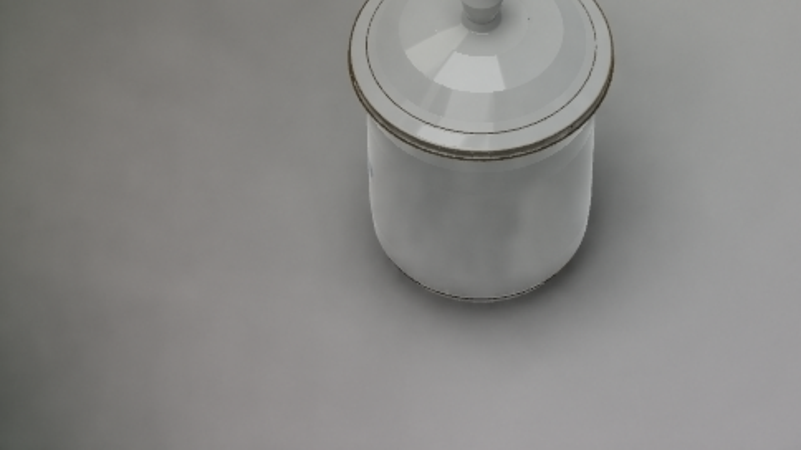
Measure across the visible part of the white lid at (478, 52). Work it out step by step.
Actual size: about 9.0 cm
Opposite edges: (349, 52), (613, 52)
Size in pixels = 613 - 349 = 264 px
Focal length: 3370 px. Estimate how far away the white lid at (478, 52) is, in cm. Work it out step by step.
Depth = focal length * actual size / size in pixels = 3370 * 9.0 / 264 = 114.9 cm
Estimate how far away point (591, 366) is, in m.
1.195
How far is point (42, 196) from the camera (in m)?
1.239
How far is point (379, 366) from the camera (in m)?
1.194
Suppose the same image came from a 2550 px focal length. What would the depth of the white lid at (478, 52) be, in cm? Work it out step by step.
Depth = focal length * actual size / size in pixels = 2550 * 9.0 / 264 = 86.9 cm
